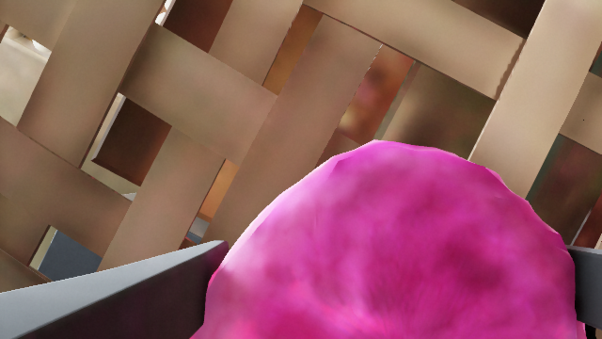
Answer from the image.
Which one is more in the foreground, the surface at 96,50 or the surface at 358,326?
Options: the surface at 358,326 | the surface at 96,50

the surface at 358,326

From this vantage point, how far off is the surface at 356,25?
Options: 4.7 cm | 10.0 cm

10.0 cm

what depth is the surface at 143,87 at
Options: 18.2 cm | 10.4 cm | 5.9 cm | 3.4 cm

10.4 cm

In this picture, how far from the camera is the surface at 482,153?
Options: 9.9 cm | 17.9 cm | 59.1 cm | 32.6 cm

9.9 cm

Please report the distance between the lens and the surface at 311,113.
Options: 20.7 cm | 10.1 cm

10.1 cm

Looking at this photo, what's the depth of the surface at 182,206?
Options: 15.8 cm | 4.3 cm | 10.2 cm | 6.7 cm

10.2 cm

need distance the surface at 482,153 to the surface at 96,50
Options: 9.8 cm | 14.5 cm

9.8 cm

